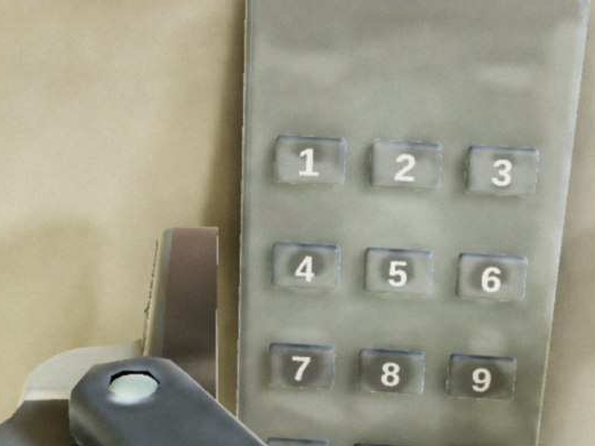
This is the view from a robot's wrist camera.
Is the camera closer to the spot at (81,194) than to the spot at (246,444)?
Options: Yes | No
No

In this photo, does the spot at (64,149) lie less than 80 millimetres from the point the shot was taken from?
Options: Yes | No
No

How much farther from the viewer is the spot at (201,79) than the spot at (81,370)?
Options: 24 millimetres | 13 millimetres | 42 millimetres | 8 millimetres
42 millimetres

